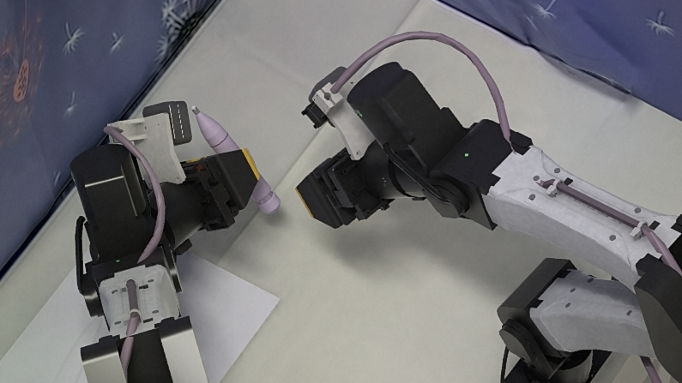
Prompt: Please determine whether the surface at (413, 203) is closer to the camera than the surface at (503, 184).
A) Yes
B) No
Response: B)

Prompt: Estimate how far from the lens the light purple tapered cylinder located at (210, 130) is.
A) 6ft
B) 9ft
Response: A)

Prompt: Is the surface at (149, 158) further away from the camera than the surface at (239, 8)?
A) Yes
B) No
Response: B)

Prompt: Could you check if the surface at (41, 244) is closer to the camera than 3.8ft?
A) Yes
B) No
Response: B)

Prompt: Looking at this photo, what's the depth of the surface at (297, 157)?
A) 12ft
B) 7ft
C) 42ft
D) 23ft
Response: B)

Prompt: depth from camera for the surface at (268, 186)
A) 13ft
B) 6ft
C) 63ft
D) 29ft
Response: B)

